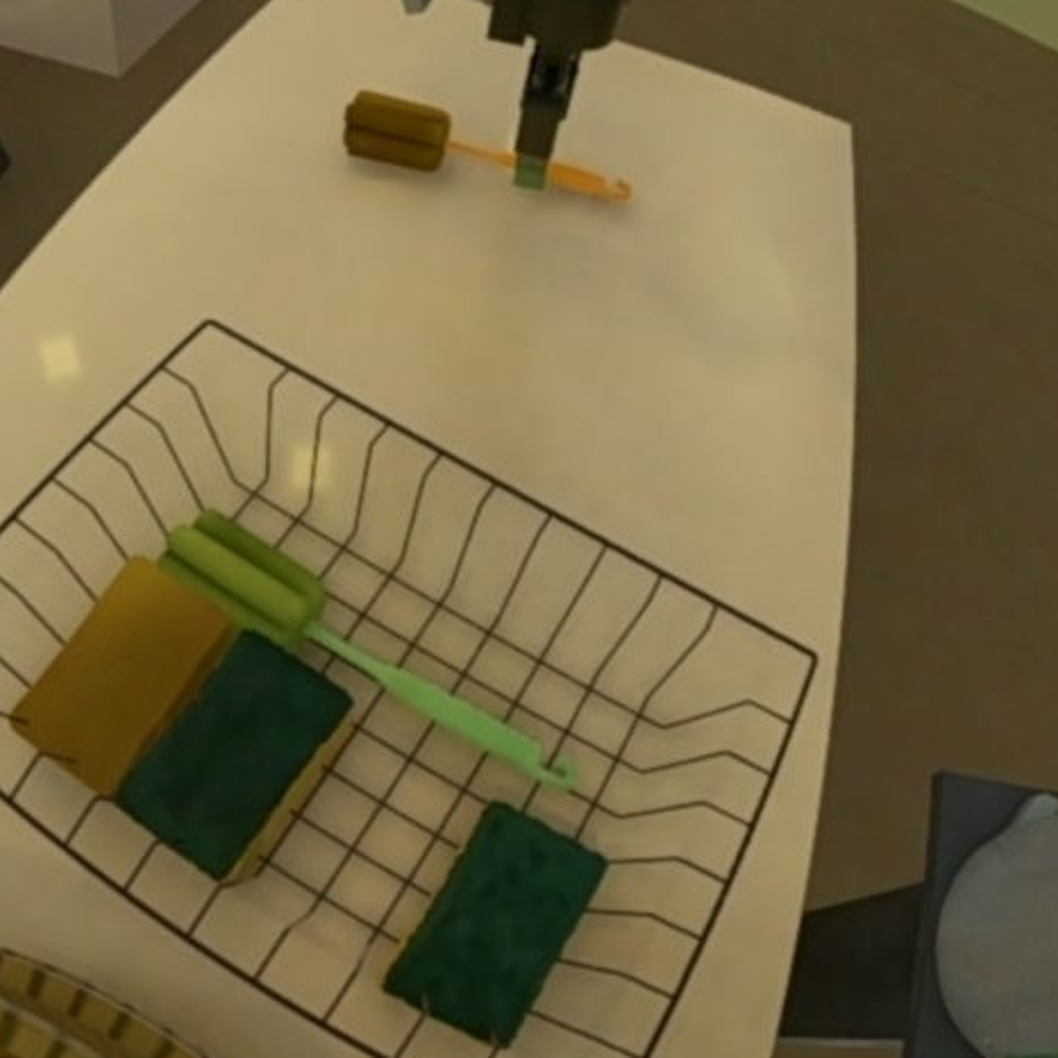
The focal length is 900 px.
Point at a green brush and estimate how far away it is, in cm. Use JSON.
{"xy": [232, 564], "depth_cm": 42.3}
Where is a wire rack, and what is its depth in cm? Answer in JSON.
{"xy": [296, 1009], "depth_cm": 28.8}
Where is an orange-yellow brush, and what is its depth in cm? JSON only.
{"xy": [396, 137], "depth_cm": 67.1}
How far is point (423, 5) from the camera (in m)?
0.56
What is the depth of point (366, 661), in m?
0.43
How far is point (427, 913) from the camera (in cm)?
35.5
